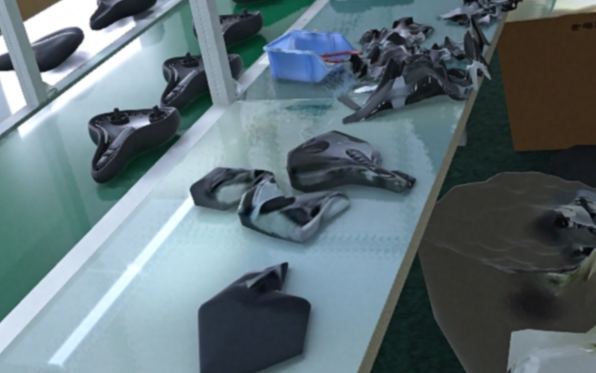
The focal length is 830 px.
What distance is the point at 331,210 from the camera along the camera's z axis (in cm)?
130.5

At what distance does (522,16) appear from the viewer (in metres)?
2.477

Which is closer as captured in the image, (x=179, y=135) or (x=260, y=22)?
(x=179, y=135)

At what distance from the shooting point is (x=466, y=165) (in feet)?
9.763

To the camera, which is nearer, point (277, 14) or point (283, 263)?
point (283, 263)

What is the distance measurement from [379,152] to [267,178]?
0.668ft

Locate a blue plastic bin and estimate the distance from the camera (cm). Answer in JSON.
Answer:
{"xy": [292, 65], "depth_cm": 184.1}

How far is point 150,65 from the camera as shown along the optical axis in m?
2.161

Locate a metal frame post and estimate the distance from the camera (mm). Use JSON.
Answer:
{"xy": [219, 56], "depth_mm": 1752}

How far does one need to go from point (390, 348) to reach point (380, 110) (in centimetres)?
79.3

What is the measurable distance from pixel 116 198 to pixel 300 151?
35.1cm

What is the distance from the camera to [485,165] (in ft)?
9.689

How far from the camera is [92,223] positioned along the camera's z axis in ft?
4.747

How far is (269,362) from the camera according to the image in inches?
39.72

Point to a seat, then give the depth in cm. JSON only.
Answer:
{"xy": [137, 136], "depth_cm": 162.6}

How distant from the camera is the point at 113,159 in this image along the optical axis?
157.3 cm

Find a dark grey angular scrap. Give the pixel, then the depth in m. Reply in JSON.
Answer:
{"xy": [278, 326], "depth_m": 1.043}

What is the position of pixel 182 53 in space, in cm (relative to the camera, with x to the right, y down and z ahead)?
(-30.5, -35.2, 220.4)

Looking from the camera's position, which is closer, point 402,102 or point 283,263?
point 283,263

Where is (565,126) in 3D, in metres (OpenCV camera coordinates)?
(0.901, -0.202, 2.851)

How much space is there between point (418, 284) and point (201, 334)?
1.433 meters
